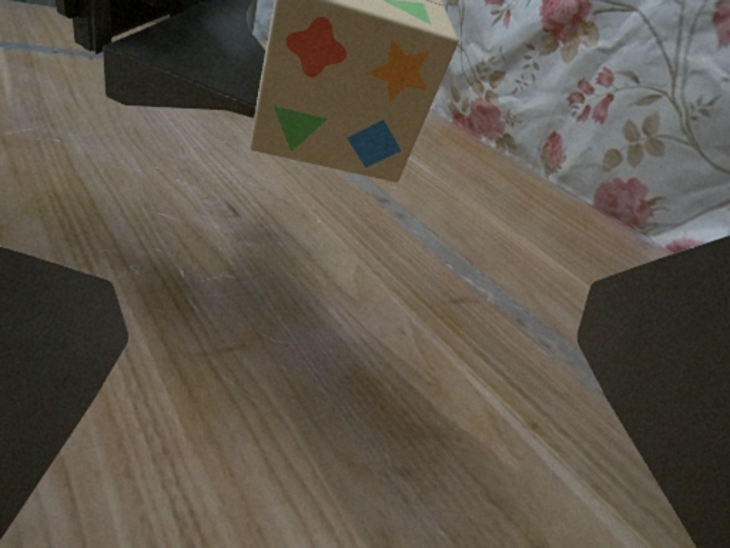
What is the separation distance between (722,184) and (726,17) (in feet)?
0.466

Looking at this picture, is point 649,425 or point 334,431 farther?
point 334,431

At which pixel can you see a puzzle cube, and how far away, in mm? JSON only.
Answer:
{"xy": [325, 73], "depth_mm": 147}

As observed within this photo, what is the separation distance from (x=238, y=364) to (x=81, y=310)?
6.99 inches

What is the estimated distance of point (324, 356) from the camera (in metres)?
0.264

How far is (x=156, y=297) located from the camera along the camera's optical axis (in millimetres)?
270

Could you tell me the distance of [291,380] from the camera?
0.245m

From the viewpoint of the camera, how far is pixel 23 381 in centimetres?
6.1

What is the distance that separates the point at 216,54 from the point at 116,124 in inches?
11.14

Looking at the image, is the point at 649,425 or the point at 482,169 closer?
the point at 649,425

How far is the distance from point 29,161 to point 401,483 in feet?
1.049

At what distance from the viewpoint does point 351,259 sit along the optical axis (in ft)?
1.154

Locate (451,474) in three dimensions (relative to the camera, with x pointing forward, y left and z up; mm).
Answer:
(222, -36, -85)

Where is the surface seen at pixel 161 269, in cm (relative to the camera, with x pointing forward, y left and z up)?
(29.1, 11.2, 0.3)

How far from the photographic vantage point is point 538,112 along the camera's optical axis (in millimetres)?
607

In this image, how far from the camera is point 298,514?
19.0cm

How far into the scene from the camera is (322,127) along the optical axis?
15.9 centimetres

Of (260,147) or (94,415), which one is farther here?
(94,415)
